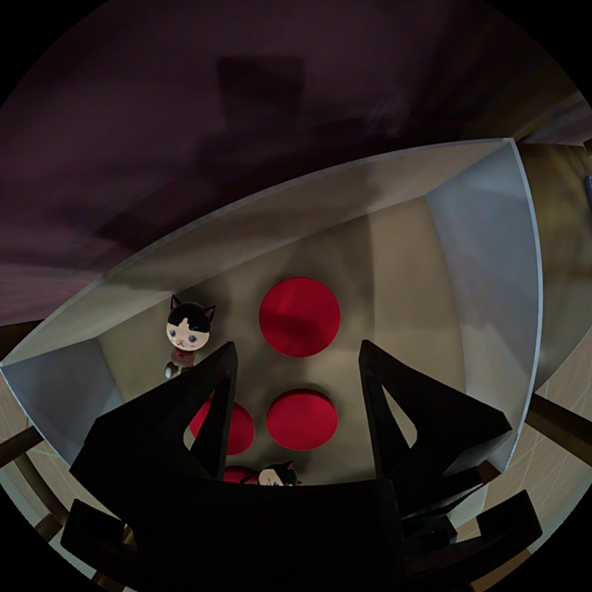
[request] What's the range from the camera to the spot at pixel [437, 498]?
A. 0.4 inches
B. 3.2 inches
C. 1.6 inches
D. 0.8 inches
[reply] C
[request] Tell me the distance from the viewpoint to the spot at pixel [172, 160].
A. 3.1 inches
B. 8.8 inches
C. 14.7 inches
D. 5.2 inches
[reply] D
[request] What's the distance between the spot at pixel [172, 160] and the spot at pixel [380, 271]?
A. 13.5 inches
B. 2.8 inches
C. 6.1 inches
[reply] C
